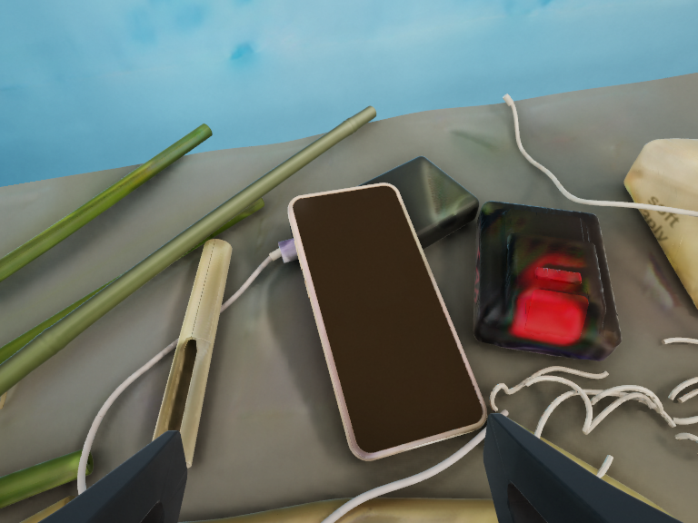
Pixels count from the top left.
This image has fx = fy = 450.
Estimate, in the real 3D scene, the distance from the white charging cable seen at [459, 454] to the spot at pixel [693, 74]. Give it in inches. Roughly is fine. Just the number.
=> 19
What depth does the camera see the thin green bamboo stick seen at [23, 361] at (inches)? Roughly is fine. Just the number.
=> 10
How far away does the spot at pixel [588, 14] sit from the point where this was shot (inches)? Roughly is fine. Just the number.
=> 38
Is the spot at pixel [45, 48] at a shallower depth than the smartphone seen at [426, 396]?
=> no
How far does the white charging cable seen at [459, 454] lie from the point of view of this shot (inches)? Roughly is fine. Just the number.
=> 9
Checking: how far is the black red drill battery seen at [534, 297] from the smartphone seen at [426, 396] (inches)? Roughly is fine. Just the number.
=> 3
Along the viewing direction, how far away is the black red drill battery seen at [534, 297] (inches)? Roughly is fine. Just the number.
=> 10
